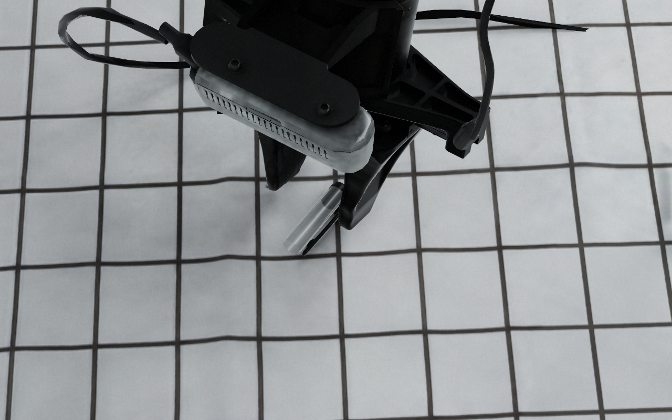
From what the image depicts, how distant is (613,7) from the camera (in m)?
1.151

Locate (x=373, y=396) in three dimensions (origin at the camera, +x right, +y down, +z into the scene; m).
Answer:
(0.017, 0.086, 1.008)

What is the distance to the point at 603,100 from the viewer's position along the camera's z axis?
1.112 metres

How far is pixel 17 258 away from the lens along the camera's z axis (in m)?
1.059

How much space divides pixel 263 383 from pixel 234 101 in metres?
0.155

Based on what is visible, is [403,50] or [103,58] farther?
[103,58]

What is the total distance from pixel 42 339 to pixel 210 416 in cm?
9.2

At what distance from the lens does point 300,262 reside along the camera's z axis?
3.464 feet

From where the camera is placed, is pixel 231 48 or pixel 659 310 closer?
pixel 231 48

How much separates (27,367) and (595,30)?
0.347 m

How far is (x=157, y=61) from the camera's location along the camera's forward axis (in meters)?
1.133

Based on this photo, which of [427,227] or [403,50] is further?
[427,227]

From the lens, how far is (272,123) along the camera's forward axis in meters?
0.921

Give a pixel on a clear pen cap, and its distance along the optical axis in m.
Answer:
(302, 230), 1.053 m

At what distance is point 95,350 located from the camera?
1027mm

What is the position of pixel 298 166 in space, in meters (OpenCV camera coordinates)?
(-0.018, -0.021, 1.065)

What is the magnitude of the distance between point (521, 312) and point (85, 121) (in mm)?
247

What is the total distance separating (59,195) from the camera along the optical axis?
1083 mm
